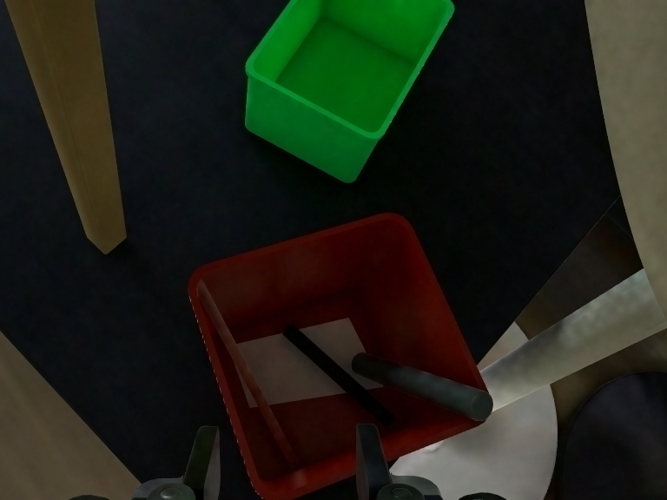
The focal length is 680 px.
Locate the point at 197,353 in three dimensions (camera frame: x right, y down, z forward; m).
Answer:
(-0.090, 0.069, 0.444)

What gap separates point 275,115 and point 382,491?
347 millimetres

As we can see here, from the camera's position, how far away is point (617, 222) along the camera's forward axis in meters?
0.941

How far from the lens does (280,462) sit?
42.5 cm

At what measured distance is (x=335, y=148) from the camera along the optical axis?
18.80 inches

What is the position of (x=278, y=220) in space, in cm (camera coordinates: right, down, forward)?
(-4.0, -2.2, 49.3)

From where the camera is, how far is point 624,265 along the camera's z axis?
1015 mm

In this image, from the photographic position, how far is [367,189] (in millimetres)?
517

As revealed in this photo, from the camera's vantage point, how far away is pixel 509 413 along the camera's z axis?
2.875ft

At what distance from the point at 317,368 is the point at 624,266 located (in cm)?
71.2

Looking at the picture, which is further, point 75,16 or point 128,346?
point 128,346

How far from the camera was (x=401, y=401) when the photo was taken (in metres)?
0.456

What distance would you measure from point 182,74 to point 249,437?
0.282 m

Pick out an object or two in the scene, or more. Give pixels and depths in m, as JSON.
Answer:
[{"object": "pinkish-brown rod", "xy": [283, 440], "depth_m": 0.412}, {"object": "green container", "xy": [370, 59], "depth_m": 0.560}, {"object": "dark grey marker", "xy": [482, 400], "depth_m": 0.360}, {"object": "dark pen", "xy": [338, 372], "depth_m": 0.442}]

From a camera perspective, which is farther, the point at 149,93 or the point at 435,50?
the point at 435,50

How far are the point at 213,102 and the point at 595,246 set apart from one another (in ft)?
2.287

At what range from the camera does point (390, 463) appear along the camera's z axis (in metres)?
0.442
